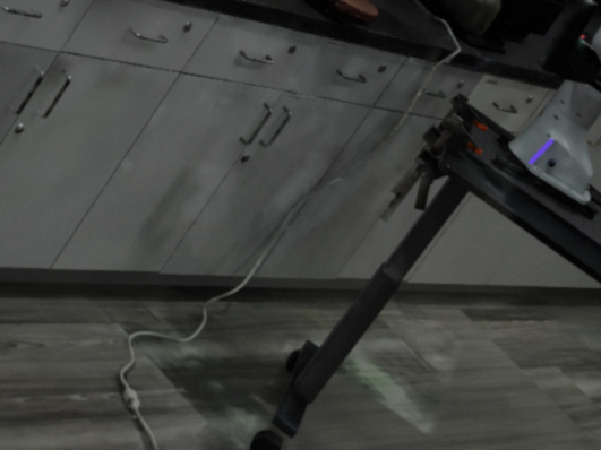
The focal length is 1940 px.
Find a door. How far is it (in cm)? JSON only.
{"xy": [298, 149], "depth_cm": 472.9}
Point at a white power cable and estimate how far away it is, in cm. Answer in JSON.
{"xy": [130, 392], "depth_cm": 424.6}
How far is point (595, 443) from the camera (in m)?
5.771
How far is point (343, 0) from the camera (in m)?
4.451
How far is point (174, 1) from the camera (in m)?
3.998
